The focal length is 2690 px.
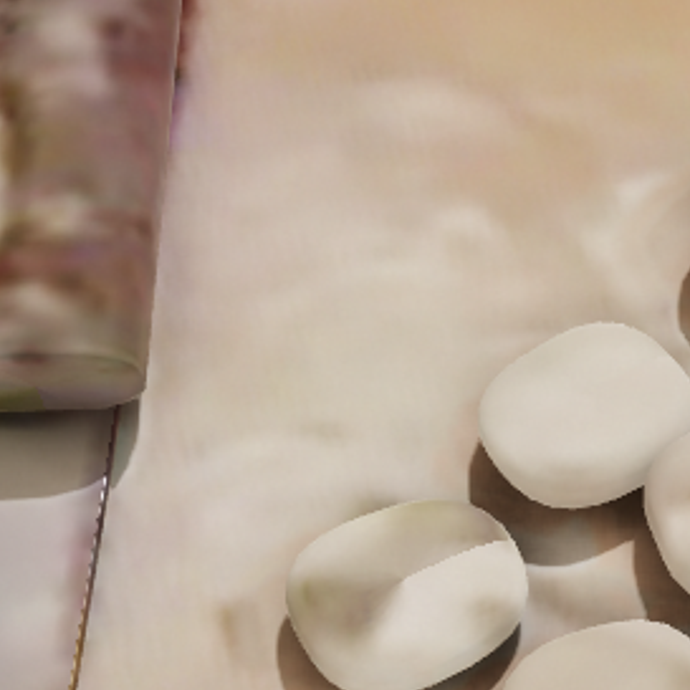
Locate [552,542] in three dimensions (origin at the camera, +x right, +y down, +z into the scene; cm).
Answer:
(3.3, 3.2, 43.3)

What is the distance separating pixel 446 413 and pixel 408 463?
0.011 m

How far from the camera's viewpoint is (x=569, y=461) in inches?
16.89

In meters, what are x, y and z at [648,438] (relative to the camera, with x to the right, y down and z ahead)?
(0.048, 0.015, 0.430)

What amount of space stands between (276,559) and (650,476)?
62 millimetres

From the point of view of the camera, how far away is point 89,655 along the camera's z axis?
43.3 centimetres

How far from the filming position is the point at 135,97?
47.1 centimetres

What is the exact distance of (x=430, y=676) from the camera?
0.416 meters

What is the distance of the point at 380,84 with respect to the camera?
0.489 metres

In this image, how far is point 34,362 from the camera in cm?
44.4

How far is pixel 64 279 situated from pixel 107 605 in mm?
55

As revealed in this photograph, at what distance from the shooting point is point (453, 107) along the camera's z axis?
48.4 cm

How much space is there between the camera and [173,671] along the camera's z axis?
0.430 meters

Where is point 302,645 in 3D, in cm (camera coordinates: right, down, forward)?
(-0.7, 4.8, 42.9)

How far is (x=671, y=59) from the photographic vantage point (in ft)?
1.586
